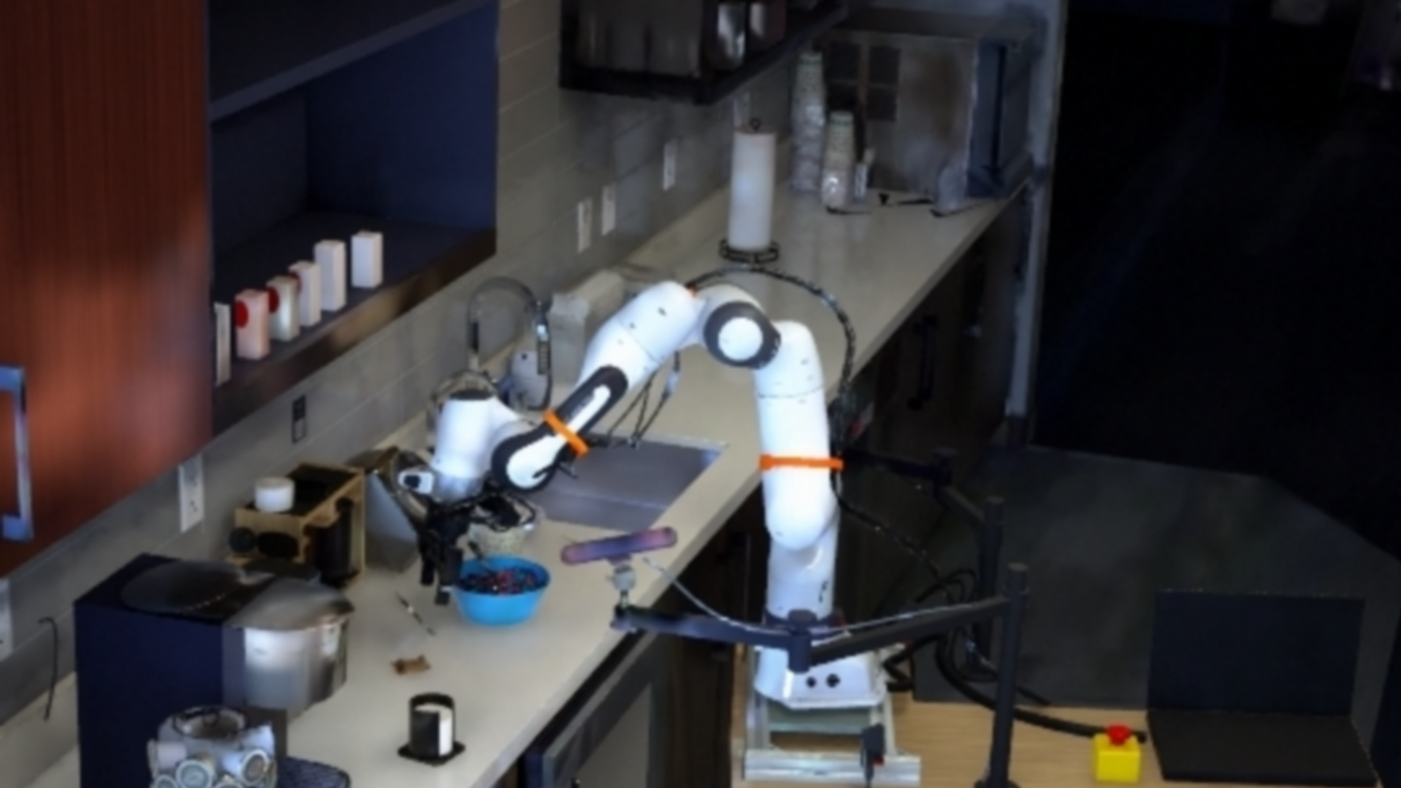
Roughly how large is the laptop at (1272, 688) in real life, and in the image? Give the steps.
Real size ≈ 34.7 cm
Edge pixels: (1147, 684), (1351, 692)
Apparent size = √((1351 − 1147)² + (692 − 684)²) = 204 px
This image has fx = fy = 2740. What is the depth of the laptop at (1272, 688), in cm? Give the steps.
Depth = focal length × real size / apparent size = 2740 × 34.7 / 204 = 466.1 cm
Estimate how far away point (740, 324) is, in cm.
426.9
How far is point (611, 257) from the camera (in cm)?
623.6
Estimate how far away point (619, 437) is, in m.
5.552
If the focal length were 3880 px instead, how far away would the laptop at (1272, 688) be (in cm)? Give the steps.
Depth = focal length × real size / apparent size = 3880 × 34.7 / 204 = 660.0 cm
